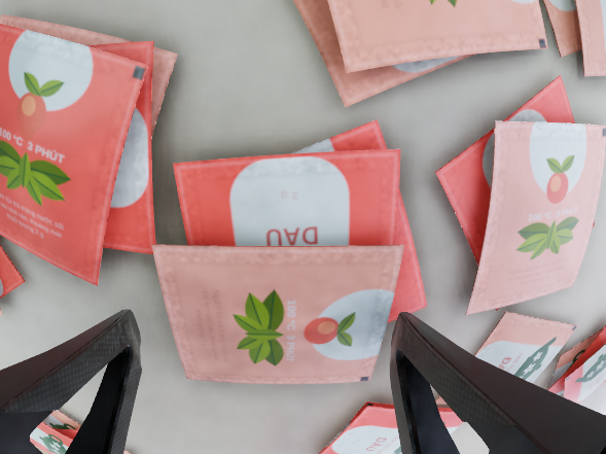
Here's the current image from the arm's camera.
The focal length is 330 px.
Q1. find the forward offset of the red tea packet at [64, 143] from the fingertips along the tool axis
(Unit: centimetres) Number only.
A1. 0.8

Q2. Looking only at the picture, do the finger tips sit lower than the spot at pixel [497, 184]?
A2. Yes

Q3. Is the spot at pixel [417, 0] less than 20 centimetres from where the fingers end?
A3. Yes

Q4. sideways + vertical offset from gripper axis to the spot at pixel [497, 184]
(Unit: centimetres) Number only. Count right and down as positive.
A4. 7.7, -4.5

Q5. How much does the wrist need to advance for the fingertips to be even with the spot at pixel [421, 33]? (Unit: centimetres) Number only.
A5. 1.6

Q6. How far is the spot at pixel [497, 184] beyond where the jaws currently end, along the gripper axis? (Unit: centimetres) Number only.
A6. 1.3

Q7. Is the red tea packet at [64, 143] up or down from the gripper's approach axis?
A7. up

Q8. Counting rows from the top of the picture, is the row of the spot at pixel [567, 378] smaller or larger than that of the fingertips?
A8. Larger

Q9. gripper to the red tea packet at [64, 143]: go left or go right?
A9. left

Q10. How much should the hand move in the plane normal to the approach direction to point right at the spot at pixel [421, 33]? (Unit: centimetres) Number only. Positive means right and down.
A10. 4.4, -8.8

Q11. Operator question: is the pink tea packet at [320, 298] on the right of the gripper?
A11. Yes

